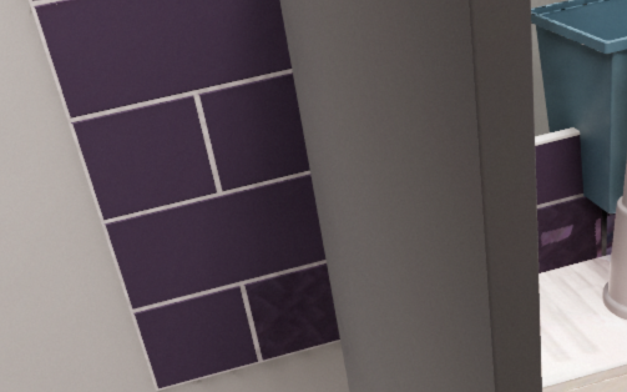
From the lens, the spot at pixel (213, 297) is about 513 millimeters away.
The distance from the camera to the spot at pixel (102, 149) comes out to 460 millimeters.
The direct distance between the spot at pixel (254, 221) and the spot at pixel (102, 149) works out to 103 millimeters.
Measured from the camera, the spot at pixel (3, 175) is 458 millimeters away.
A string stretched from the spot at pixel (3, 175) to the spot at pixel (340, 122) would measure 216 millimeters.
